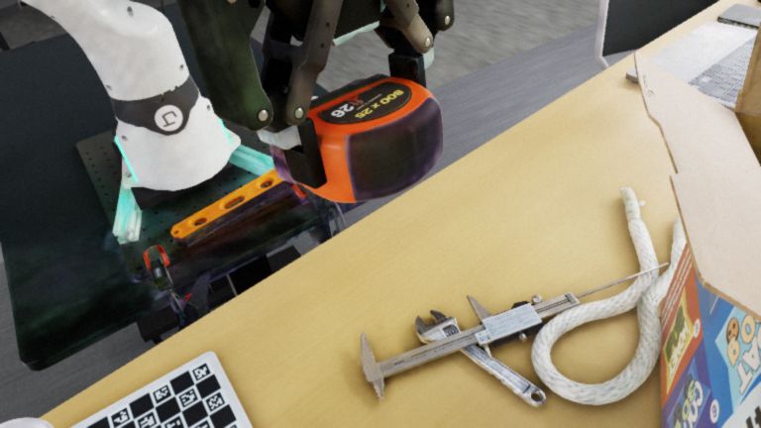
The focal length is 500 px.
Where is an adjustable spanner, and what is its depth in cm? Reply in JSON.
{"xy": [513, 379], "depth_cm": 47.2}
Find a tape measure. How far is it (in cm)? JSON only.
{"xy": [358, 121], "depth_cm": 24.6}
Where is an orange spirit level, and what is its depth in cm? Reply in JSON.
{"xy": [229, 211], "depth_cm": 70.9}
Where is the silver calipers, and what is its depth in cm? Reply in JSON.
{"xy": [516, 319], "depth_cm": 51.1}
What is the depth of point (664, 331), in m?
0.485
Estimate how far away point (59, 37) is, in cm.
139.0
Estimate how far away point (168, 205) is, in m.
0.765
